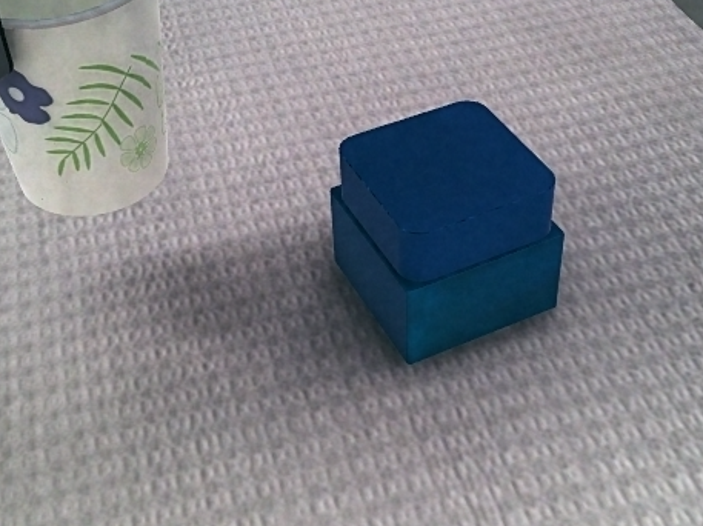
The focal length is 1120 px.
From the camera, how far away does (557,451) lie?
1.209 ft

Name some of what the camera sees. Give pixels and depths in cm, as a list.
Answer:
- white paper cup (111,74): 33.9 cm
- blue block (436,259): 36.9 cm

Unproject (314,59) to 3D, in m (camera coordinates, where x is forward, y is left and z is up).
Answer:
(0.547, 0.018, 0.100)

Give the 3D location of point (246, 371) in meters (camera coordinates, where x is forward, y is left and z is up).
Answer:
(0.400, 0.037, -0.038)

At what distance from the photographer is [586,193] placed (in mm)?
464

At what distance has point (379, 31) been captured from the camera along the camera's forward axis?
0.563 metres

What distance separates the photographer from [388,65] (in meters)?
0.541

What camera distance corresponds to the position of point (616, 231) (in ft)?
1.462

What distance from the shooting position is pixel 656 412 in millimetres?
378

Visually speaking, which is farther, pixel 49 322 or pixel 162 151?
pixel 49 322

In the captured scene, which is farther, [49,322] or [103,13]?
[49,322]

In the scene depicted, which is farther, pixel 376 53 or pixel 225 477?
pixel 376 53

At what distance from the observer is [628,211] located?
454 mm

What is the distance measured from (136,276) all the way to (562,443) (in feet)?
0.576

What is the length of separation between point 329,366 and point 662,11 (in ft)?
0.941

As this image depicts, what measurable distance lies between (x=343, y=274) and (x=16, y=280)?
0.417ft

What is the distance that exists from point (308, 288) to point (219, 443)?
0.078 m

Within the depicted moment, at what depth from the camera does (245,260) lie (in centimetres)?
44.2
